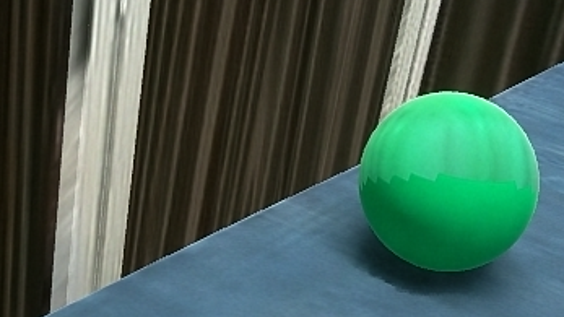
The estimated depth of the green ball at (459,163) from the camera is 28.9 cm.
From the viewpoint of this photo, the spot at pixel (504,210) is 29.3 cm away.
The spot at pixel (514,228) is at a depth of 30.0 cm.
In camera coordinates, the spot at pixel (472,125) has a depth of 29.5 cm.
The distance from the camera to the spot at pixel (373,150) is 31.0 cm.
